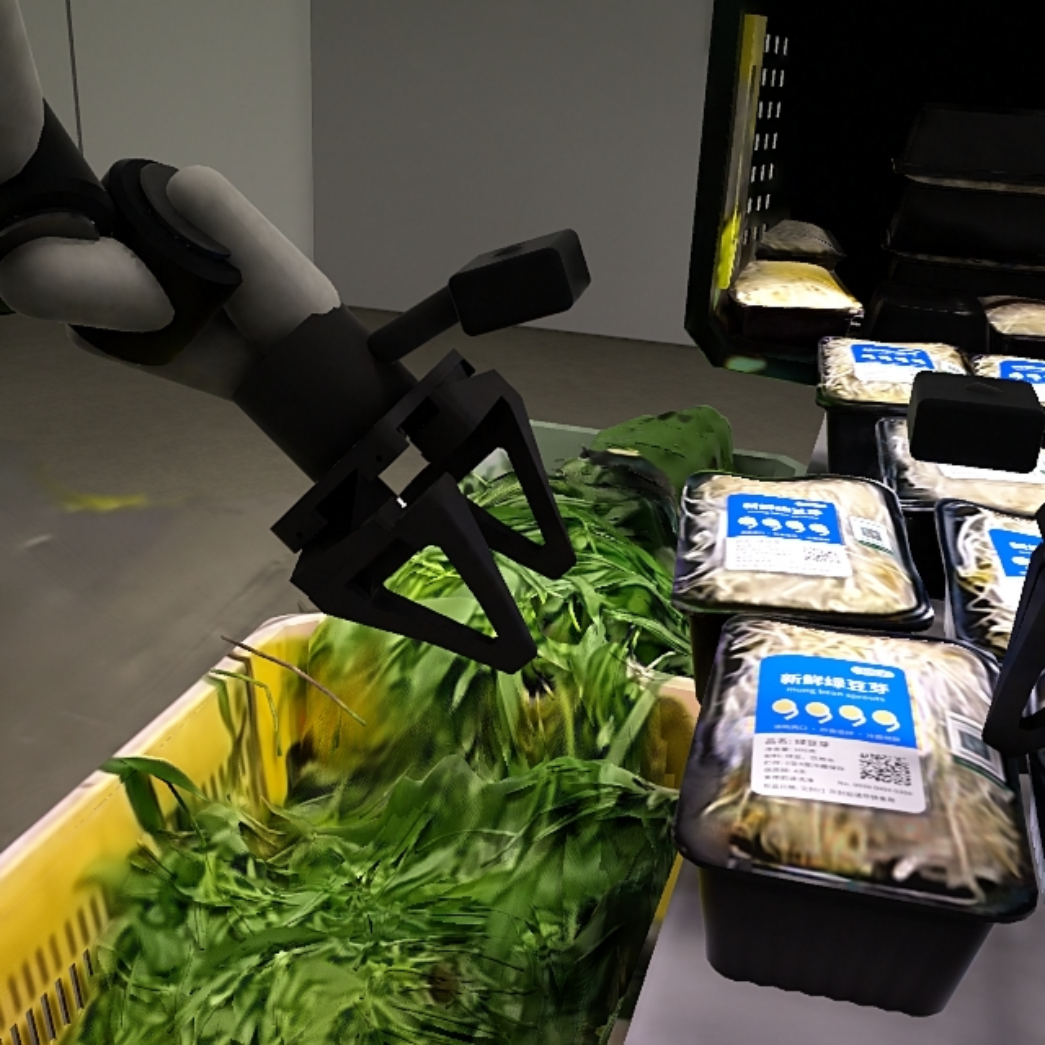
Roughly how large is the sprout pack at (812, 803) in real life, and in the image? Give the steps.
Actual size ≈ 12.2 cm
Edges: (682, 777), (1029, 847)
Size in the image = √((1029 − 682)² + (847 − 777)²) = 354 px
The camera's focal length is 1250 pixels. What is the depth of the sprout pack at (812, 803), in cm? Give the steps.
Depth = focal length × actual size ÷ size in the image = 1250 × 12.2 ÷ 354 = 43.1 cm
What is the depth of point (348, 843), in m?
1.01
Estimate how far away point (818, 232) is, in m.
1.30
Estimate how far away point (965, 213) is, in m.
1.21
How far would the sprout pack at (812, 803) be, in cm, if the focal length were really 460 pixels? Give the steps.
Depth = focal length × actual size ÷ size in the image = 460 × 12.2 ÷ 354 = 15.9 cm
